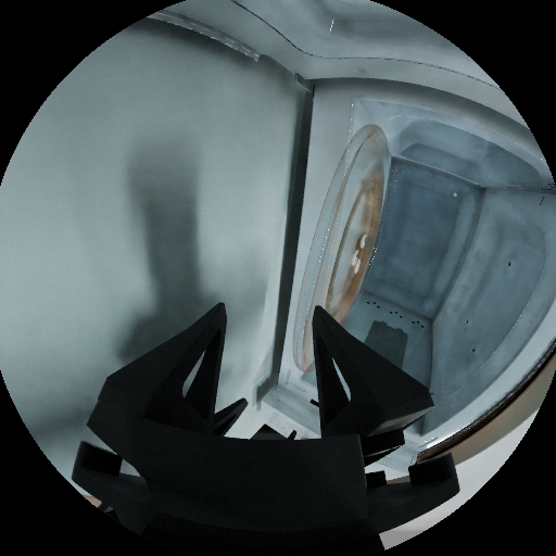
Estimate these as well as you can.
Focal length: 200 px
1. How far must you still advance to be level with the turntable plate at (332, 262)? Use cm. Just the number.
2.8
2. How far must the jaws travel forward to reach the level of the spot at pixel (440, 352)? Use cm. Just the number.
3.8
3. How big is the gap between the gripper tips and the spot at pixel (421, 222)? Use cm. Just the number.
34.8
